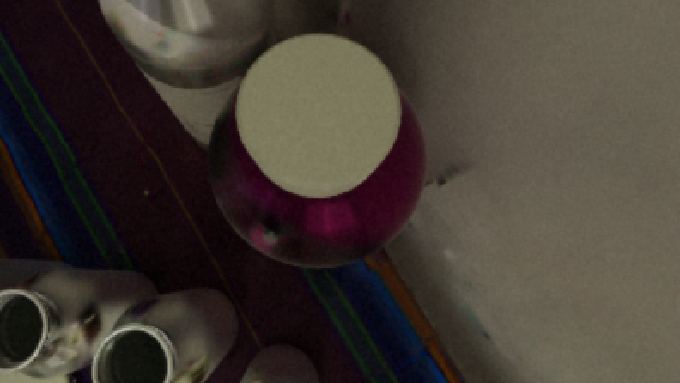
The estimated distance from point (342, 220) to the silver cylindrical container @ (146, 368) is 191 millimetres.
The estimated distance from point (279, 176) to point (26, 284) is 189 millimetres.
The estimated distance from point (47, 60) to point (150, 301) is 271 millimetres.
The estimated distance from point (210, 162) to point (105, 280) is 139 millimetres.
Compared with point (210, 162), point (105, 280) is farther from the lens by 88 millimetres.
